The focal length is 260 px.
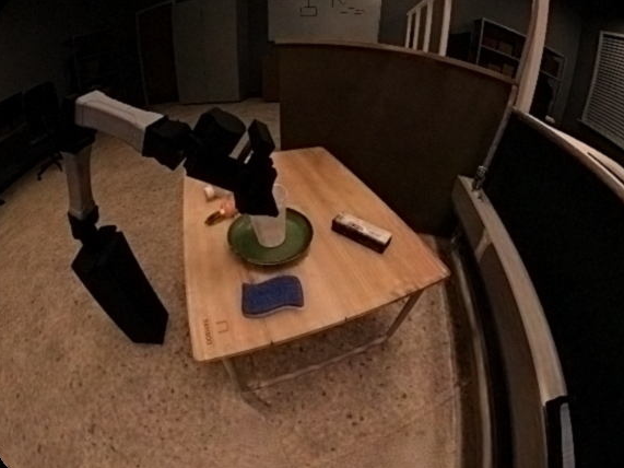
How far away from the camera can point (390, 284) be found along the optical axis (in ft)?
1.781

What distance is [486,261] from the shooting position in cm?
70.1

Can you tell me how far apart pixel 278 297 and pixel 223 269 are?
15.8cm

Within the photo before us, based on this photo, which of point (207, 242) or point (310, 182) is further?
point (310, 182)

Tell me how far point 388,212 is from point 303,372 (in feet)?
1.881

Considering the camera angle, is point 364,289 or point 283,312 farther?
point 364,289

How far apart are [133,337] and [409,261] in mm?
975

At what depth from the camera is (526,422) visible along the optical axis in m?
0.325

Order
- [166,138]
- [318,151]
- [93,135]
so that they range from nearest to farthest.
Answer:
[166,138]
[93,135]
[318,151]

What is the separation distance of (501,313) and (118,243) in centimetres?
109.6

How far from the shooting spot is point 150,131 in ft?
1.106

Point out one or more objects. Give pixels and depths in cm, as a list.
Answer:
- blue sponge (273, 293): 49.2 cm
- translucent plastic cup (269, 229): 56.0 cm

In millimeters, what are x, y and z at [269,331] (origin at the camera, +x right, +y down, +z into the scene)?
(-77, 177, 450)

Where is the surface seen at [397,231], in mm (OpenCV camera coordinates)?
(229, -7, 683)

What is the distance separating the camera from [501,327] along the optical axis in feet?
1.807

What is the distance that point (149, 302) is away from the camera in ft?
2.549

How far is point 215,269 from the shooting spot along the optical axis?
55.7 centimetres

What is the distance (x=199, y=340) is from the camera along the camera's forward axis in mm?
423
